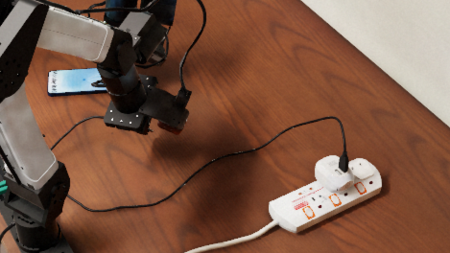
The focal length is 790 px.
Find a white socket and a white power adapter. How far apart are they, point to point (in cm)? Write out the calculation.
White socket: at (286, 211), depth ≈ 128.0 cm
White power adapter: at (334, 175), depth ≈ 129.1 cm
Difference in the image plane ≈ 9.9 cm
Depth difference = 129.1 − 128.0 = 1.1 cm
Straight-line distance = √(difference in the image plane² + depth difference²) = √(9.9² + 1.1²) = 10.0 cm
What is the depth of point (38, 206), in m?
1.159
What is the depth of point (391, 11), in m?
1.501
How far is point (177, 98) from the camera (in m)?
1.281
